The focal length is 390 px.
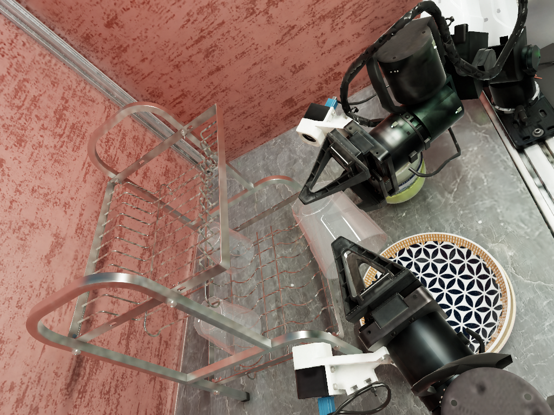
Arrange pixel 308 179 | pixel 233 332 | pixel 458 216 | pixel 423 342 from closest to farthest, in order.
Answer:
1. pixel 423 342
2. pixel 308 179
3. pixel 233 332
4. pixel 458 216

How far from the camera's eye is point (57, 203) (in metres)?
0.758

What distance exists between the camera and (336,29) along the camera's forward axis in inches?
35.14

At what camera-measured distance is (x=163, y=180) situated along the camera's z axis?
104.6 cm

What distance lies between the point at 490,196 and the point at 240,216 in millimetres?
553

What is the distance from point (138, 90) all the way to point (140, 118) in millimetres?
75

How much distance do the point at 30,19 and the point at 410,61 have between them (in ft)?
2.822

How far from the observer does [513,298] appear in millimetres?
495

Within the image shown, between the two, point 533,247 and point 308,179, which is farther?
point 533,247

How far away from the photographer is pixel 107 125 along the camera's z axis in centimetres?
60.6

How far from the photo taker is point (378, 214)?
0.728 meters

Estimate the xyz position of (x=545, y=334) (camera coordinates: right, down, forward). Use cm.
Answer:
(33.0, 15.6, 48.5)

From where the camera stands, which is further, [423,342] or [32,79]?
[32,79]

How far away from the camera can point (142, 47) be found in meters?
0.920

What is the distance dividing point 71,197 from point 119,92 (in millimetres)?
348

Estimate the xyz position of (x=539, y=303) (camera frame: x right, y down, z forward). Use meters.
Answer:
(0.335, 0.124, 0.505)

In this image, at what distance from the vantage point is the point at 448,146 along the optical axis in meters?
0.714
